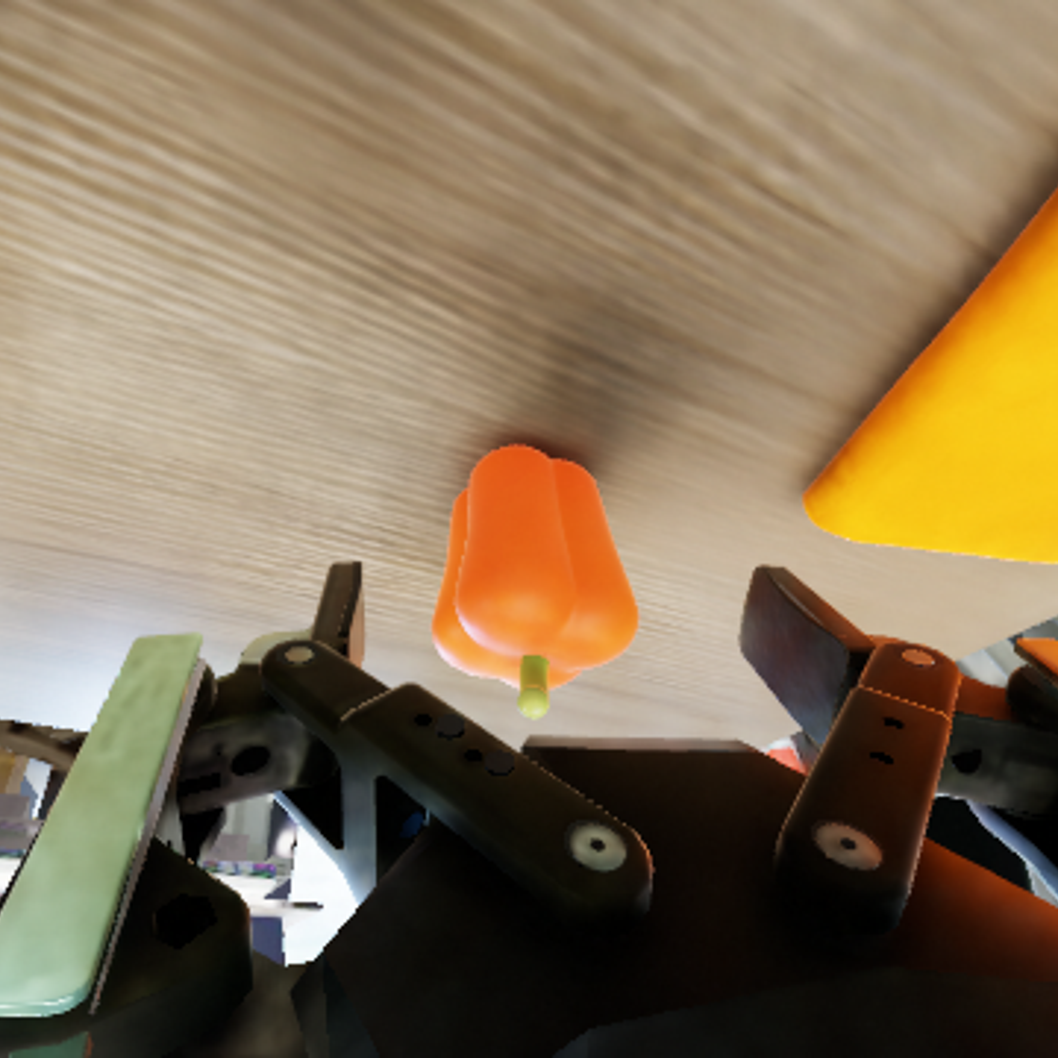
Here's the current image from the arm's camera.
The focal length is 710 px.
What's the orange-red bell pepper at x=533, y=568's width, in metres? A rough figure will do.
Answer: 0.05 m
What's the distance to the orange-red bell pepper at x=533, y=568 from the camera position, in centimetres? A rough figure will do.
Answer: 16 cm
